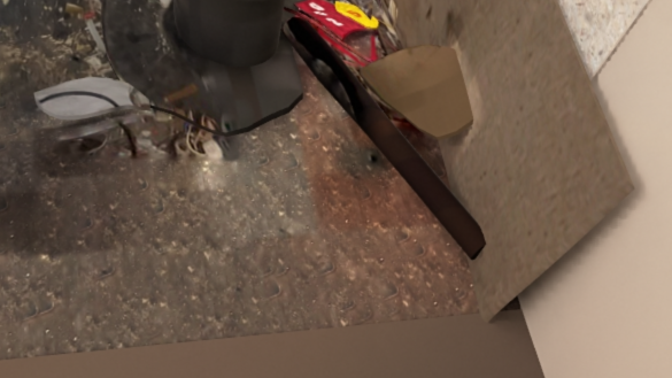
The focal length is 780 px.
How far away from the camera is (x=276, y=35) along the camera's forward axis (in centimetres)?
81.8

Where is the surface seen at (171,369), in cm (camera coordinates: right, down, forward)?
(-14.1, 15.5, 65.4)

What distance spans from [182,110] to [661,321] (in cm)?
47.4

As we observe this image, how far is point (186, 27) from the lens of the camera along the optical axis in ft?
2.644

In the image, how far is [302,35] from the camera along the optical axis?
2.780 ft

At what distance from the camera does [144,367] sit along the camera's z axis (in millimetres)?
650

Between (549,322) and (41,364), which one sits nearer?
(41,364)

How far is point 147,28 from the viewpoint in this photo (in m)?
0.838

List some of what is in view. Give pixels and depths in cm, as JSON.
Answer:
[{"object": "dark grey cylinder", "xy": [228, 27], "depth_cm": 77.5}]

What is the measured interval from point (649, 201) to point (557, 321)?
16.4 cm

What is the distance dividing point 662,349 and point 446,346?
7.81 inches

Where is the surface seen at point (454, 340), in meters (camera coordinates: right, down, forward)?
(0.105, 0.137, 0.720)

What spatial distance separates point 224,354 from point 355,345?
0.385ft

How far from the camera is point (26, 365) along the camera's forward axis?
630 mm

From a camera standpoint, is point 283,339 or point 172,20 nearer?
point 283,339

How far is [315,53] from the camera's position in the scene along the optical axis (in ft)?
2.741

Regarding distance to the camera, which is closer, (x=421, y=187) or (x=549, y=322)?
(x=549, y=322)

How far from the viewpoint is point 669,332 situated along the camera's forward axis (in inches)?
21.90
